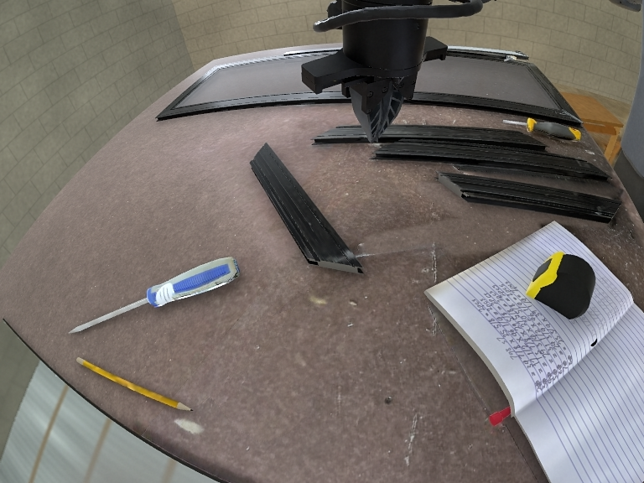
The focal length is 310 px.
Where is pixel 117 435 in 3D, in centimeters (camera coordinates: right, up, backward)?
(-20.6, -19.5, -22.3)

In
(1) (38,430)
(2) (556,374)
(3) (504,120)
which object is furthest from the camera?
(3) (504,120)

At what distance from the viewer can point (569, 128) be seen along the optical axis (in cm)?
41.9

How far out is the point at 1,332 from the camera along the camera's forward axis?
322mm

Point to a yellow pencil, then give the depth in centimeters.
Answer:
[180, 406], 24.3 centimeters

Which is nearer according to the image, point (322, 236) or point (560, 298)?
point (560, 298)

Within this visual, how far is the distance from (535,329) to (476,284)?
0.247 feet

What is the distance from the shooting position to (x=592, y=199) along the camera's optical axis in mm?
324

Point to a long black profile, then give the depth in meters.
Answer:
(547,160), 0.389 meters

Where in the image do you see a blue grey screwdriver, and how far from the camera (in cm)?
[172,288], 31.6 cm

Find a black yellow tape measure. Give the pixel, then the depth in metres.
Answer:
(556,277), 0.217 metres

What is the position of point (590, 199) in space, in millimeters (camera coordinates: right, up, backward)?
(382, 59, -324)

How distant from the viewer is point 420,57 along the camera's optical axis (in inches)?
8.14

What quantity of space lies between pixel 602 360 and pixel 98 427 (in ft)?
1.669

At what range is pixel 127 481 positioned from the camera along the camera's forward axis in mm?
191

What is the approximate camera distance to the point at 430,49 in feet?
0.743

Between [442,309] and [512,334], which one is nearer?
[512,334]

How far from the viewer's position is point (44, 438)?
21.2cm

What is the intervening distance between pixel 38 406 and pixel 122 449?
170 mm

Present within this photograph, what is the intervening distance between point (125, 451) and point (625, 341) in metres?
0.509

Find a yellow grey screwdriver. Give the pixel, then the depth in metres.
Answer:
[534, 126], 0.448 metres

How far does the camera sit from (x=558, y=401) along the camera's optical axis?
0.608 feet
